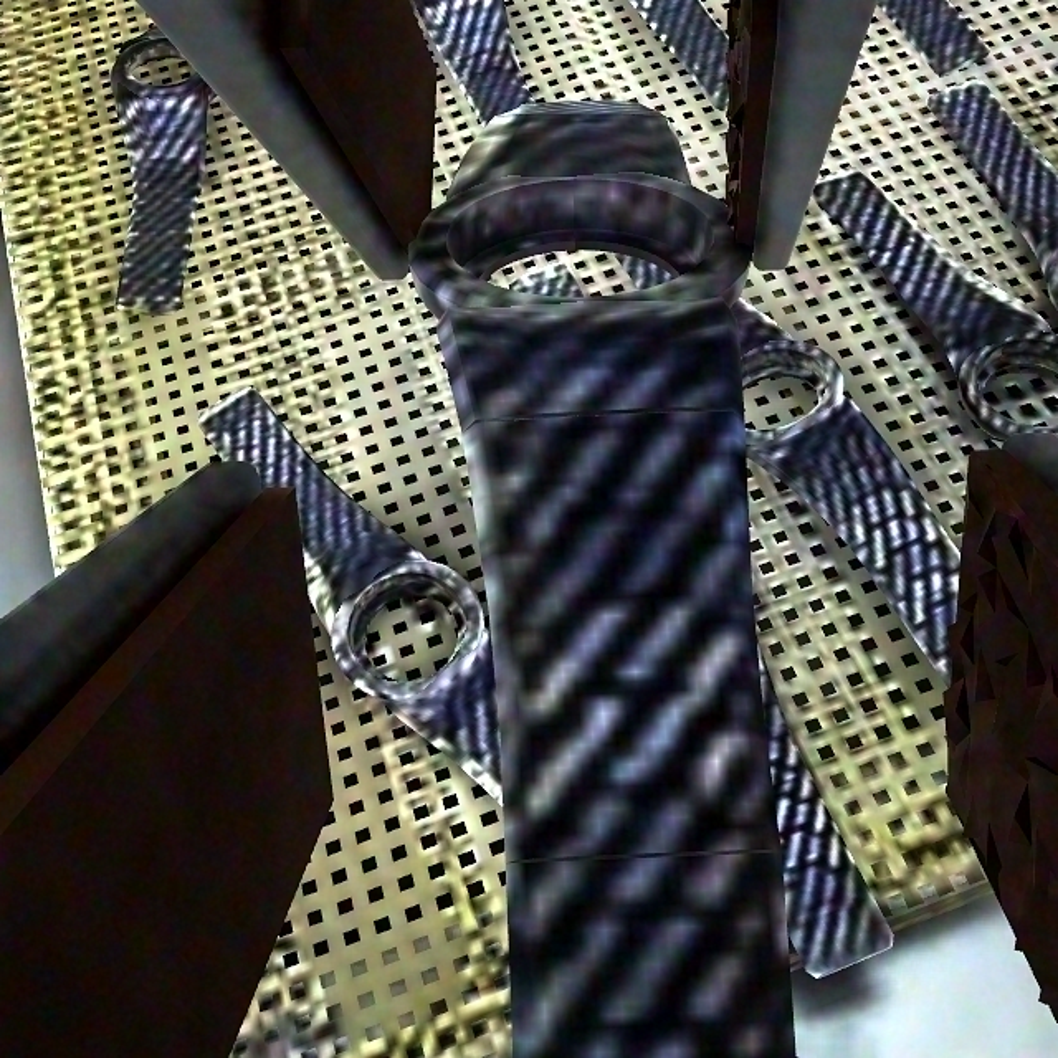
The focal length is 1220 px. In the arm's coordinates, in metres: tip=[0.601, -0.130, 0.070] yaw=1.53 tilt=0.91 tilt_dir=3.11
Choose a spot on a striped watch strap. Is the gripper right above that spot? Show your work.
Striped watch strap: at (967, 306)
Going straight down, the gripper lands at: (628, 699)
Error right in the picture ≈ 0.095 m
Error up in the picture ≈ 0.198 m
Picture right, in the arm's axes = (cos(yaw), sin(yaw)) = (cos(1.53), sin(1.53)) = (0.041, 0.999)
Picture up, in the arm's axes = (-sin(yaw), cos(yaw)) = (-0.999, 0.041)
Move = error right × picture right + error up × picture up = 0.095 × (0.041, 0.999) + 0.198 × (-0.999, 0.041) = (-0.194, 0.103) m
New position = tip + move = (0.601, -0.130) + (-0.194, 0.103) = (0.407, -0.027) m
Length of the move = √((-0.194)² + 0.103²) = 0.220 m
Lined up (within 0.02 m)? 0.220 ≥ 0.02, so no
